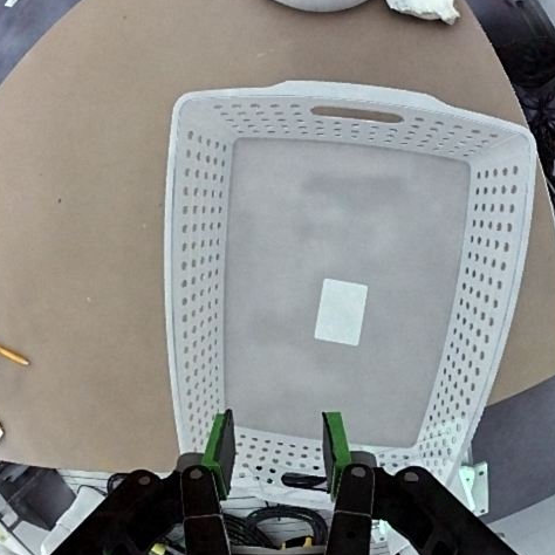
What lateral correction lines the TCP up with the white plastic basket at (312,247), in centimeters?
2.6 cm to the right

In the end effector frame, what up/down move lines me up with the white plastic basket, in centimeters?
7.4 cm up

Tell me if point (324,193) is further right than the fingers. Yes or no?
yes

What's the approach-axis offset to the white plastic basket from the fingertips, in centimeters?
11.7 cm

Determine the left-right offset of point (238,40) from the fingertips. (in centimeters)
3.6 cm to the left

